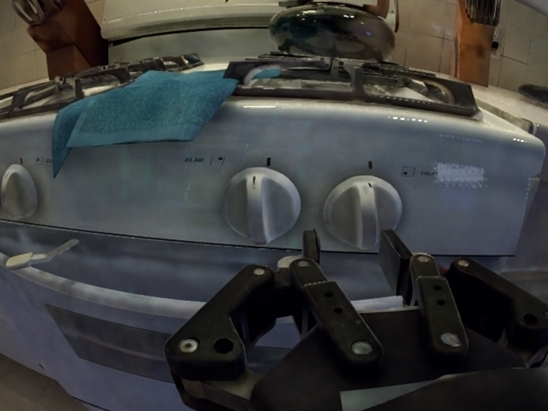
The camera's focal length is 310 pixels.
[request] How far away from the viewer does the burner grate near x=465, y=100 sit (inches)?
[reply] about 10 inches
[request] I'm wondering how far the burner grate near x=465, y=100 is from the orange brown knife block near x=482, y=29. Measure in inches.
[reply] about 16 inches
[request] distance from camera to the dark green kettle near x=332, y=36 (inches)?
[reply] about 15 inches
